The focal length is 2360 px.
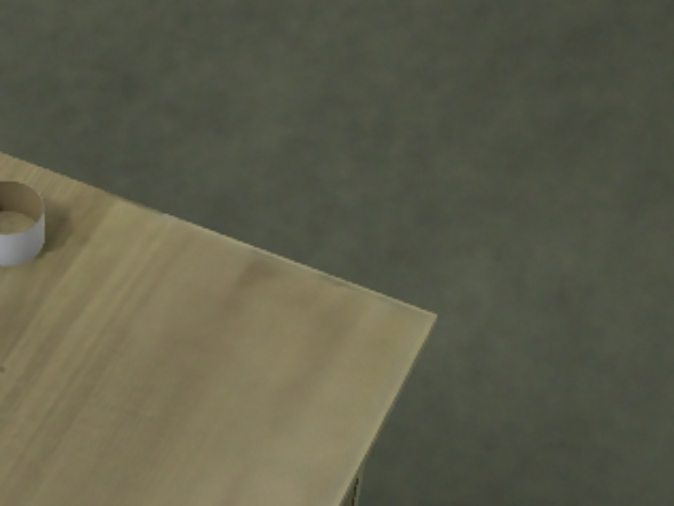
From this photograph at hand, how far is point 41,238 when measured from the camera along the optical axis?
8.151ft

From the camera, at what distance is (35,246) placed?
247.8cm

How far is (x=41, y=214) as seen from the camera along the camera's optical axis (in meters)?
2.496

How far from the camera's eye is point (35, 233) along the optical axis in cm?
246.3

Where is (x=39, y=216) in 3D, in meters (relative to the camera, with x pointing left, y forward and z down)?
(0.317, 2.507, -0.039)

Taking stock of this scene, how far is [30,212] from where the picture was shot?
8.262 ft

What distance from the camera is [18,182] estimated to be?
2.493 meters

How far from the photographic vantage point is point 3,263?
247.3cm

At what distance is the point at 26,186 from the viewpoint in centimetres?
249.3

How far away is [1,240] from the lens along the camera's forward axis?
2.446 meters
